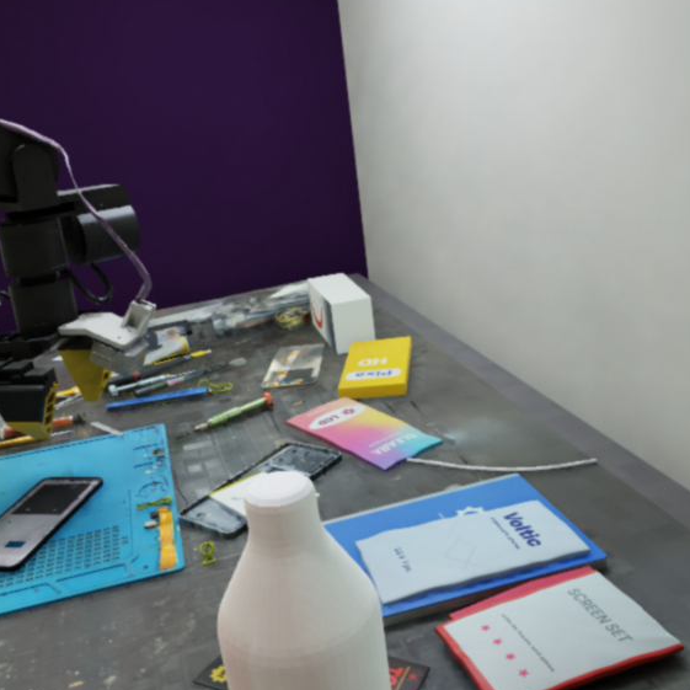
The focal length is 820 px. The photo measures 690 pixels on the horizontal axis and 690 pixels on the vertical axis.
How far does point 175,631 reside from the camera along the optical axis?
612mm

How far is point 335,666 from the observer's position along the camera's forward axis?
1.137ft

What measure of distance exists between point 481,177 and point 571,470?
434 millimetres

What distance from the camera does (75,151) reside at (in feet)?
4.707

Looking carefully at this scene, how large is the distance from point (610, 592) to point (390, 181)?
949 millimetres

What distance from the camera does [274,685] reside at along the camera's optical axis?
1.137 feet

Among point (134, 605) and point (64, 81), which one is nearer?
point (134, 605)

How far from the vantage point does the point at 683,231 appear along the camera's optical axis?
69.5 cm

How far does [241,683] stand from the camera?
35.7 cm

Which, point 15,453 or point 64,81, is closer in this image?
point 15,453

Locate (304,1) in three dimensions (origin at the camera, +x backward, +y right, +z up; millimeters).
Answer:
(-1474, -73, 614)

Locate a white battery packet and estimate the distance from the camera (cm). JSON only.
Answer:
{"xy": [442, 563], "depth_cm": 62.4}

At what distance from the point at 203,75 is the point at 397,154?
396 millimetres

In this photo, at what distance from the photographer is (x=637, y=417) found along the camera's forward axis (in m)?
0.814

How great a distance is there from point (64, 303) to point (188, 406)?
12.42 inches

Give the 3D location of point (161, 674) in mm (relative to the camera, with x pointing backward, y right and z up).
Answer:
(-568, -129, -232)

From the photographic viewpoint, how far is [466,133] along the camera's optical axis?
1.070 m

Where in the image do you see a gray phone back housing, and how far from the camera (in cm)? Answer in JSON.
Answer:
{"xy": [315, 466], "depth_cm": 83.6}

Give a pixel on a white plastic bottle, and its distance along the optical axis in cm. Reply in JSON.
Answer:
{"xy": [309, 645], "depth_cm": 34.3}

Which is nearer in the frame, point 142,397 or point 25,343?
point 25,343
